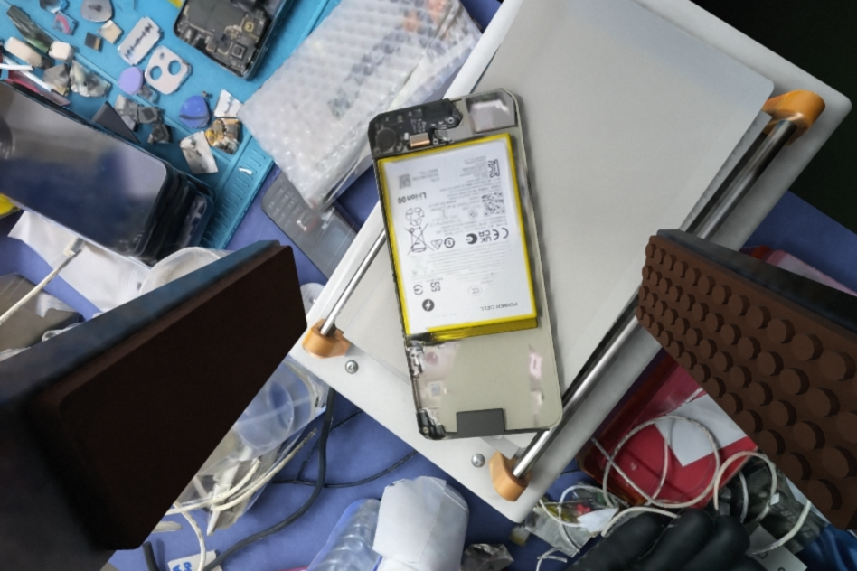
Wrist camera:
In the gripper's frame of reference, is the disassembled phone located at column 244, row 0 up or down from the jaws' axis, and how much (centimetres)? The up/down move of the end effector in its own frame that lines it up with the disassembled phone located at column 244, row 0 is 12.7 centimetres up.
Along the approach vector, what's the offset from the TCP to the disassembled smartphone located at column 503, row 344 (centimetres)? About 7.6 centimetres, forward only.
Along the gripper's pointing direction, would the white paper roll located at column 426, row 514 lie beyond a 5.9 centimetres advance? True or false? True.
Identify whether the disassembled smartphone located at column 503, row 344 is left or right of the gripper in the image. Right, I think.
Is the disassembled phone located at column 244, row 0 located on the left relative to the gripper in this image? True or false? True.
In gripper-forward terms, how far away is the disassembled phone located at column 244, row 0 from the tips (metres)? 0.284 metres ahead.
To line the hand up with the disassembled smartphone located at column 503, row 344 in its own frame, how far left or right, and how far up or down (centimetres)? Move the gripper 2.0 centimetres right and 6.7 centimetres down.
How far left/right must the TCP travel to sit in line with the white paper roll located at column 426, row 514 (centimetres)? Just about 2.6 centimetres left.
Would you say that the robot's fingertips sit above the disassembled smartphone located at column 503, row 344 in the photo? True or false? True.
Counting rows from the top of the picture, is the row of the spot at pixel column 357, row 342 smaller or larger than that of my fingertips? The row number is larger for the spot at pixel column 357, row 342.
